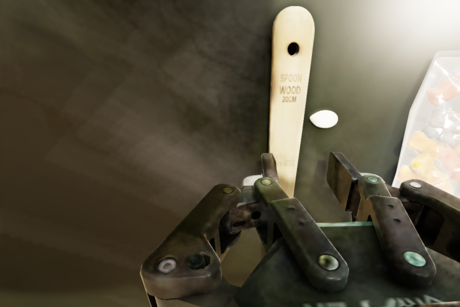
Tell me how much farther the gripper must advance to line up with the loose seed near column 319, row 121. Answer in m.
Roughly 0.012 m.
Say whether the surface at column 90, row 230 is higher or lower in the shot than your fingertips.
Lower.
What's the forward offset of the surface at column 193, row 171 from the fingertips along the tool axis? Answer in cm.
Roughly 1.3 cm.
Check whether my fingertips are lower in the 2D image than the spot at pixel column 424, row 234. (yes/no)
No.
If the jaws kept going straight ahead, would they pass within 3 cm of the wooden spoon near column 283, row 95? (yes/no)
No.
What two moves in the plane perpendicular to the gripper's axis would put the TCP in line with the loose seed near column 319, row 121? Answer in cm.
Right by 1.4 cm / up by 2.6 cm.
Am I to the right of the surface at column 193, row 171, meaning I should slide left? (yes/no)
Yes.
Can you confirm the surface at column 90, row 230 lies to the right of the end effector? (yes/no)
No.
